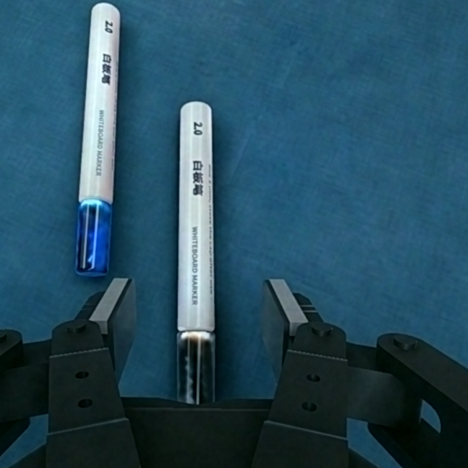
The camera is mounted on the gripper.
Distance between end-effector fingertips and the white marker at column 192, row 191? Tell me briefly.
About 2.4 in from the white marker at column 192, row 191.
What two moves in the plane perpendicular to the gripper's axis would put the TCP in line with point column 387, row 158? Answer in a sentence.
In the end effector's frame, pointing the fingers straight at point column 387, row 158 calls for a shift of 3.7 in right and 1.8 in up.
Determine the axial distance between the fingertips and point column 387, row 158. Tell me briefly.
Approximately 3.1 in.
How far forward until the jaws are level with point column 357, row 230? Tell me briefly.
Around 2.3 in forward.
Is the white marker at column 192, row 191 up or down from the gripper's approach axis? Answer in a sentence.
In the gripper's own frame, pointing straight at the white marker at column 192, row 191 requires the gripper to move up.
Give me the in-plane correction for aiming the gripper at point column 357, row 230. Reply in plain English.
2.9 in right and 0.6 in up in the gripper's own frame.
